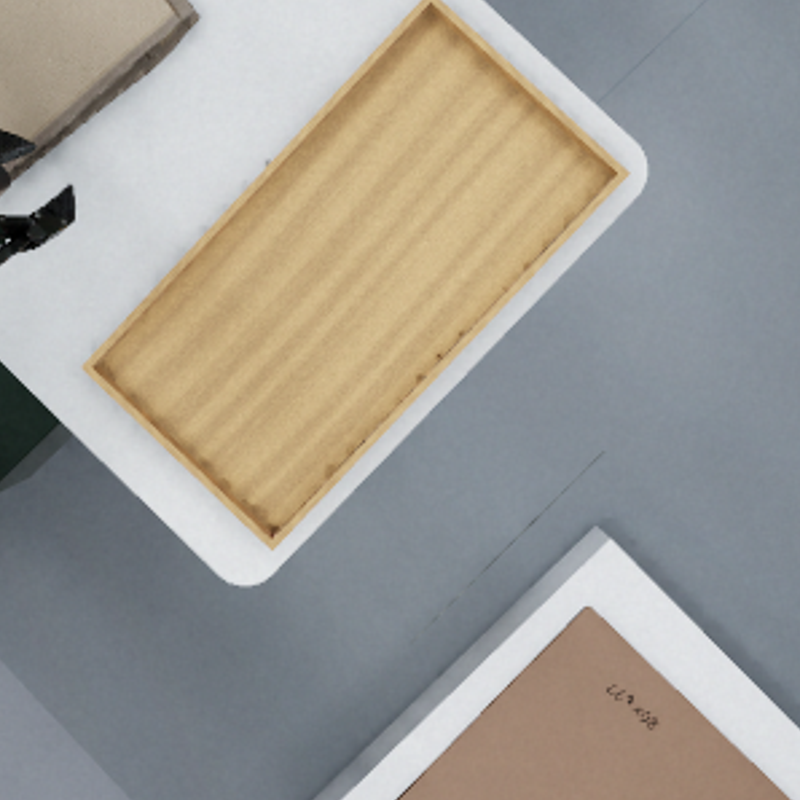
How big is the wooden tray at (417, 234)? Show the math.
Real size ~ 48.3 cm
Edge pixels: (187, 450), (520, 93)
Size in pixels = sqrt((520 - 187)**2 + (450 - 93)**2) = 488 px
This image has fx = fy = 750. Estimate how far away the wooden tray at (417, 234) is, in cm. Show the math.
Depth = focal length * real size / size in pixels = 750 * 48.3 / 488 = 74.2 cm
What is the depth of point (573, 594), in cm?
141.6
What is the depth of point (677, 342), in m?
1.509
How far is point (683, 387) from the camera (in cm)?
150.7
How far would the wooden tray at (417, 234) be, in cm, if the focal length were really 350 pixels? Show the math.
Depth = focal length * real size / size in pixels = 350 * 48.3 / 488 = 34.6 cm
